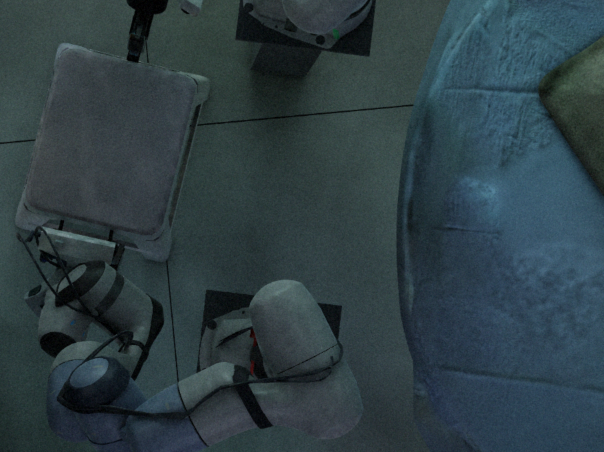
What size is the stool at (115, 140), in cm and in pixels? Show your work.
True size ~ 31.1 cm
Endpoints: (94, 228), (134, 61)
Size in pixels = sqrt((134 - 94)**2 + (228 - 61)**2) = 172 px
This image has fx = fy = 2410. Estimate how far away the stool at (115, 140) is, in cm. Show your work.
Distance = focal length * true size / size in pixels = 2410 * 31.1 / 172 = 435.8 cm
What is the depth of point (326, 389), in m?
3.657
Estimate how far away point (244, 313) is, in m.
4.039
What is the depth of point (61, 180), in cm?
436.9
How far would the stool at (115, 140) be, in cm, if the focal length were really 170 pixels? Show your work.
Distance = focal length * true size / size in pixels = 170 * 31.1 / 172 = 30.7 cm
